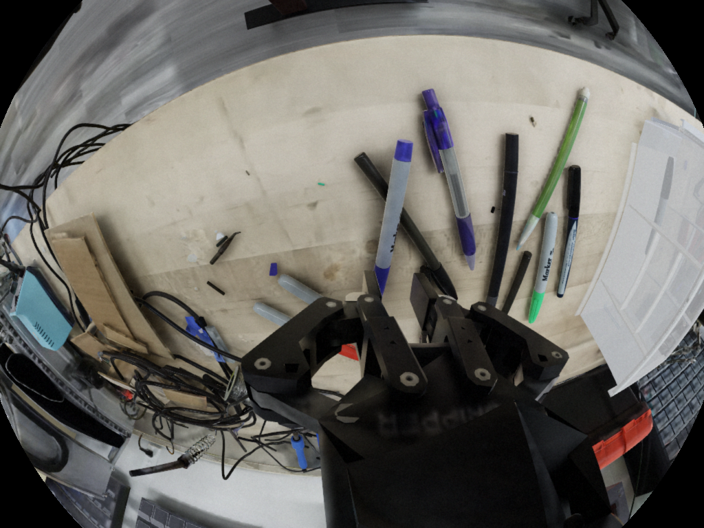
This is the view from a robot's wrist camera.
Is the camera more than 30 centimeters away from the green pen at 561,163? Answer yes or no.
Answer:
No
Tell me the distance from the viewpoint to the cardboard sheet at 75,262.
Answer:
16.1 centimeters
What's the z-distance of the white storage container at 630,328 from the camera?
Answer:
14.5 centimeters
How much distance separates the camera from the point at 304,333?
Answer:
9.7 centimeters
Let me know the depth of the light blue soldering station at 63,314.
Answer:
24.8 centimeters
